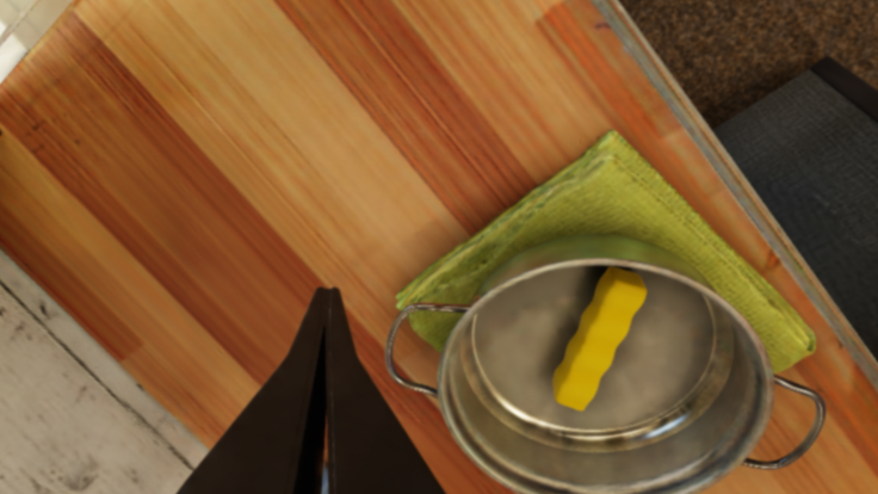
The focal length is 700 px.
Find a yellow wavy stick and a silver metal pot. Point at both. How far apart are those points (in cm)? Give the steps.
Yellow wavy stick: pixel (622, 294), depth ~ 21.5 cm
Silver metal pot: pixel (706, 389), depth ~ 23.7 cm
Gap in the image plane ~ 5.1 cm
Depth gap = 23.7 - 21.5 = 2.2 cm
Straight-line distance = sqrt(gap in the image plane**2 + depth gap**2) = sqrt(5.1**2 + 2.2**2) = 5.6 cm
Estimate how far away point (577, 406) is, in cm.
23.7
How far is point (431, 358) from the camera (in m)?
0.27
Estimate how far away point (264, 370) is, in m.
0.29
